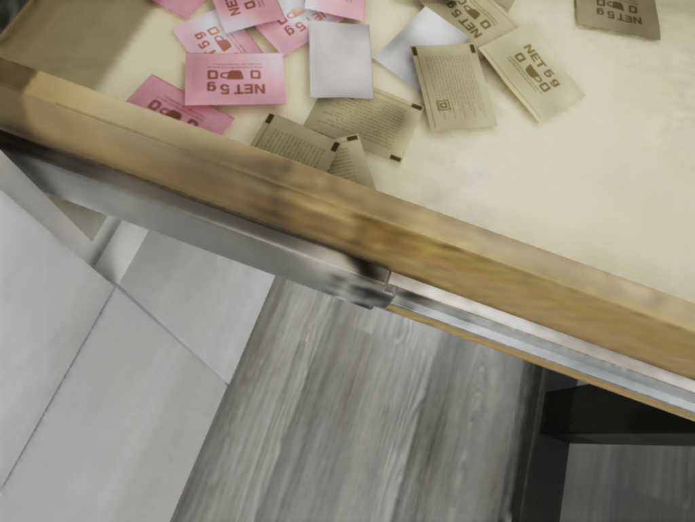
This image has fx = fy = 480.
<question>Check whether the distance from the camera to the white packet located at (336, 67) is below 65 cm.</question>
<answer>Yep.</answer>
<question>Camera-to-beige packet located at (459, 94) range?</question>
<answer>30.0 cm, roughly.</answer>
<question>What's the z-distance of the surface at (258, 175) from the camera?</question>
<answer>Looks like 18.0 cm.</answer>
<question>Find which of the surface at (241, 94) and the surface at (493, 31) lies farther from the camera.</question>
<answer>The surface at (493, 31) is the more distant one.</answer>
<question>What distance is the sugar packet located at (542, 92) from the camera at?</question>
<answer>The sugar packet located at (542, 92) sits about 30.9 cm away.</answer>
